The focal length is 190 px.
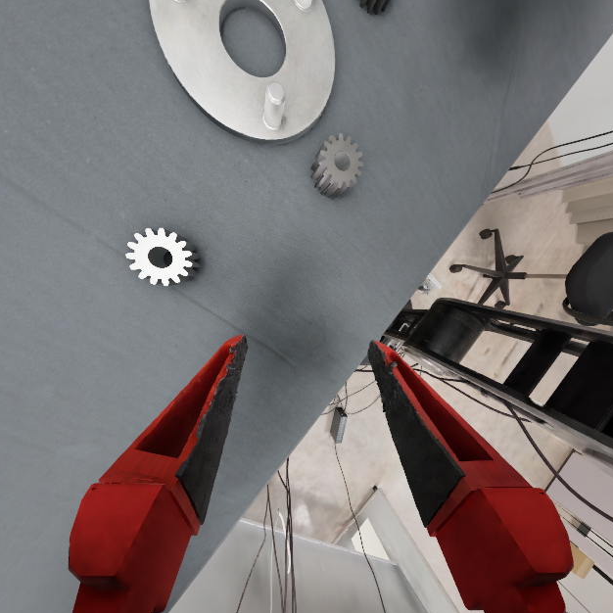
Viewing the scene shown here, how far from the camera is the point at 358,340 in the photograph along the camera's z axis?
0.230 m

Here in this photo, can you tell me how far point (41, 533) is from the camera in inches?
6.66

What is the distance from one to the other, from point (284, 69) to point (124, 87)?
0.121m

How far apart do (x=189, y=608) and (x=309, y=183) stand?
1094mm

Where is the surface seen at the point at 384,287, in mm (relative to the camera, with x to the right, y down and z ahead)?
(95, -23, 227)

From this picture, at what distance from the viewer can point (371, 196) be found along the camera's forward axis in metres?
0.201

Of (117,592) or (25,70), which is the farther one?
(25,70)

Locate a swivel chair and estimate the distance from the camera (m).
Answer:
(595,277), 0.947 m

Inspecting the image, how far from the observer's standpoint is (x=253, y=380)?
200mm

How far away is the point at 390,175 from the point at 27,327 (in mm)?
350

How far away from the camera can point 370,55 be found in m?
0.176

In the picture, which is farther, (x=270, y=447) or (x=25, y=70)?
(x=270, y=447)

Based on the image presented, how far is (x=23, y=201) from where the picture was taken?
0.422 ft

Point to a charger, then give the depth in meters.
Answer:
(342, 418), 1.270 meters

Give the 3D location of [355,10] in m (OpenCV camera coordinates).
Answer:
(0.045, -0.267, 0.166)

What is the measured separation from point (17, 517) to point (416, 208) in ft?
1.601

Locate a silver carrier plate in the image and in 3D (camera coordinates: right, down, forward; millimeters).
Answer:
[200, 21], at (-77, -206, 132)

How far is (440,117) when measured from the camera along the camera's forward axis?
208mm

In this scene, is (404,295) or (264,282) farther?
(404,295)

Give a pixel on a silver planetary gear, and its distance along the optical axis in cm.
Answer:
(334, 171), 16.1 cm

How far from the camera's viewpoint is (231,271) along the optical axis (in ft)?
0.574
